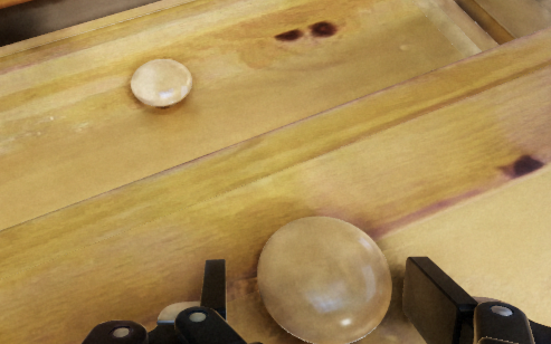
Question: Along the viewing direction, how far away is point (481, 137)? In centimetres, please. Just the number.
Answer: 21.3

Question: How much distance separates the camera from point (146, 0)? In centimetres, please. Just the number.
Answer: 62.5

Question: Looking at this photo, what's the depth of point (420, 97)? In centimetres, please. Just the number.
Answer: 22.8

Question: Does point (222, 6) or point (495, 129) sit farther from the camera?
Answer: point (222, 6)

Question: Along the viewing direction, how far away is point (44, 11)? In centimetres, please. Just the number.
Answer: 56.2

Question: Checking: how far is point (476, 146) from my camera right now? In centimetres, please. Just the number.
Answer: 21.0

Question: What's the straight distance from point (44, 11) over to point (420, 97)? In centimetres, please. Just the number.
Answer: 52.2

